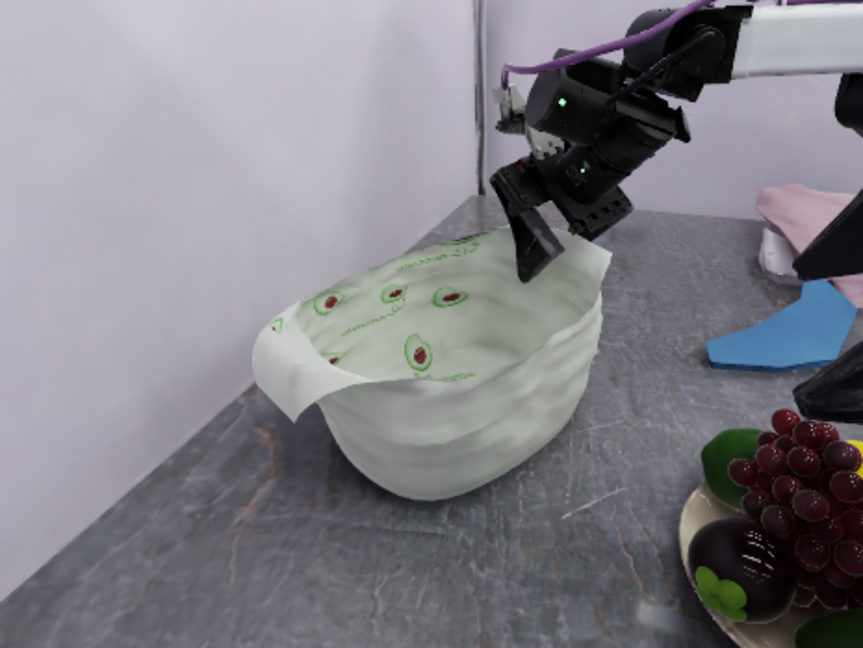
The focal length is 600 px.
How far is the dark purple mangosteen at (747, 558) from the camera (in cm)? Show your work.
Physical size ~ 6.1 cm
Endpoints: (720, 614), (763, 527)
Size in pixels = sqrt((763 - 720)**2 + (614 - 527)**2) = 97 px
Distance = focal length * physical size / size in pixels = 600 * 6.1 / 97 = 37.7 cm
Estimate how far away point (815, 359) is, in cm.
64.6
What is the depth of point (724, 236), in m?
0.977
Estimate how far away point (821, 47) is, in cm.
50.4
